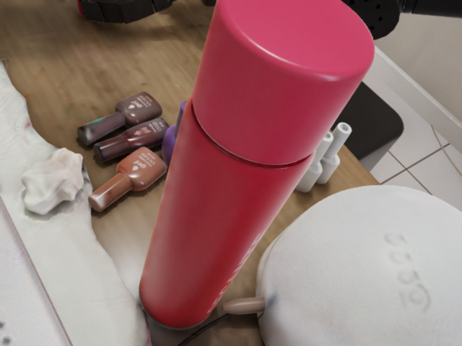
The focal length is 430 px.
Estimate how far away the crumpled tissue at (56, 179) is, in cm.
30.7
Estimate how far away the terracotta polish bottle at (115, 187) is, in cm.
36.3
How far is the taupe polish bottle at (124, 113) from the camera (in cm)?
40.5
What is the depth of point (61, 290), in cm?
29.6
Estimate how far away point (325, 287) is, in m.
0.283
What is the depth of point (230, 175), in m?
0.164
